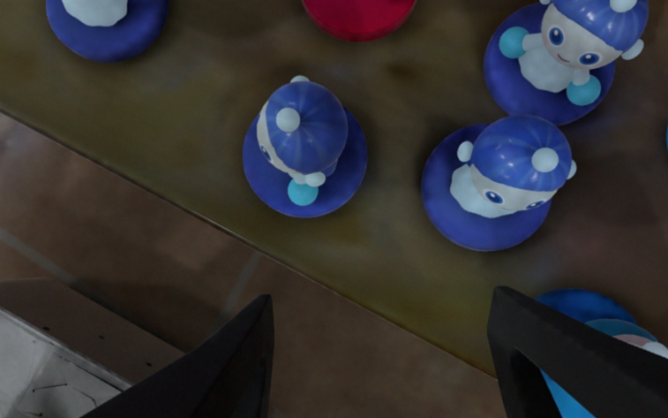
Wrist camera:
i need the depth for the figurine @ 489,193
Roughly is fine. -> Roughly 13 cm from the viewpoint.
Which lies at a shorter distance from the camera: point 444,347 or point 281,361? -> That's point 444,347.
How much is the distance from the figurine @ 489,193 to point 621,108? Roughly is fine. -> It's about 8 cm.
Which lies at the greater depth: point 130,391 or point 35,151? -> I think point 35,151.
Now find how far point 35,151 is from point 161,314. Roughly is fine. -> That's roughly 39 cm.
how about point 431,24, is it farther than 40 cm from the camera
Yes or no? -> No
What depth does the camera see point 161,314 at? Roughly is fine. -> Approximately 84 cm.
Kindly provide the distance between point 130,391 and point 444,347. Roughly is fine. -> ~12 cm
